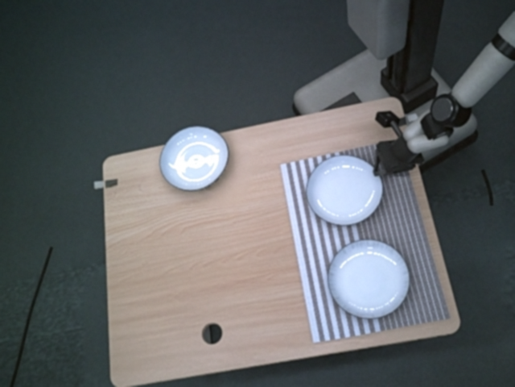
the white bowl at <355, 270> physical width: 0.6 feet
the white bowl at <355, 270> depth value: 4.3 feet
